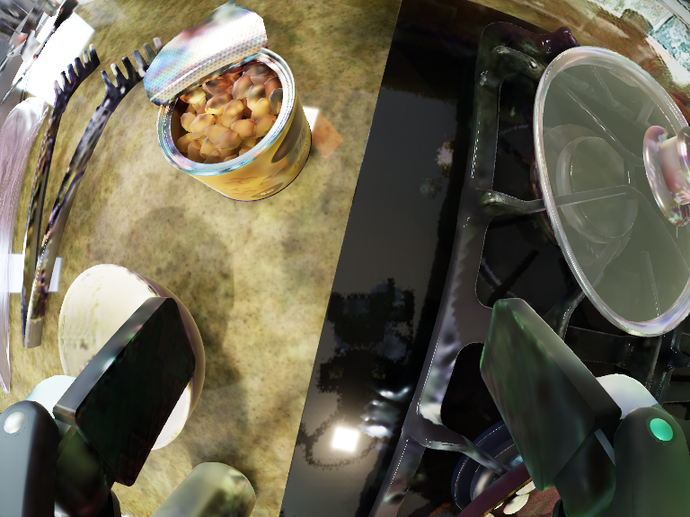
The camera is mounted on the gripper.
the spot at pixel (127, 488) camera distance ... 7.8 inches
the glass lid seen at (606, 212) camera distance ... 4.5 inches
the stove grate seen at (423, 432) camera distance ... 5.7 inches
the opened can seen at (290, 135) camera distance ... 6.2 inches
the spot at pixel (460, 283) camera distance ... 6.5 inches
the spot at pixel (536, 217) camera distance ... 7.6 inches
